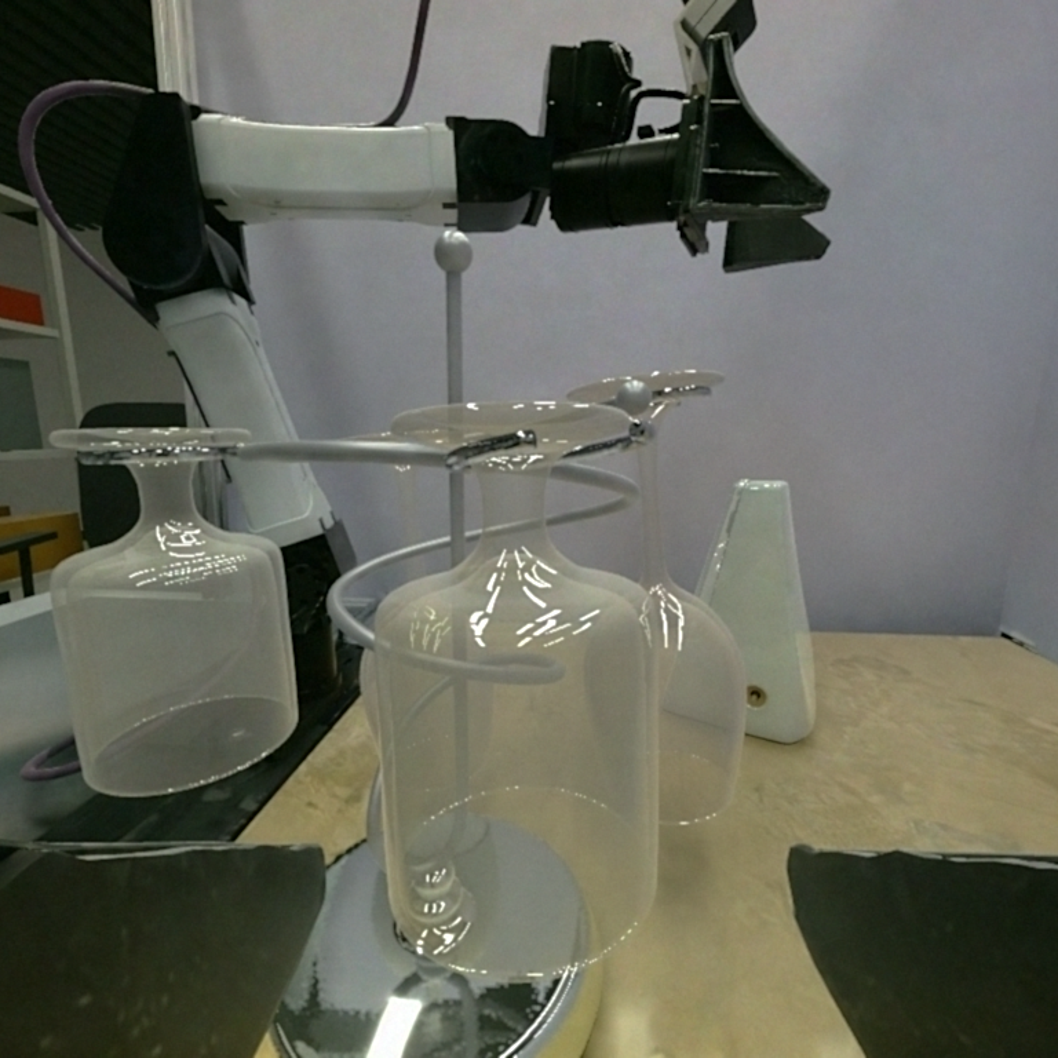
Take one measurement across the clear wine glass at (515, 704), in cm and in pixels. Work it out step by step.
Physical span ≈ 11.3 cm
Edges: (515, 401), (515, 982)
Apparent span = 982 − 401 = 581 px
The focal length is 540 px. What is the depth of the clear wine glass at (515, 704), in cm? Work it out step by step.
Distance = focal length × physical span / apparent span = 540 × 11.3 / 581 = 10.5 cm
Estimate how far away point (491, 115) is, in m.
0.65
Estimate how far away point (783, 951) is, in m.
0.25
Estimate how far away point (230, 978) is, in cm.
7.0
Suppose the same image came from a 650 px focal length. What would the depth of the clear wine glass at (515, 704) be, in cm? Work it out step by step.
Distance = focal length × physical span / apparent span = 650 × 11.3 / 581 = 12.6 cm
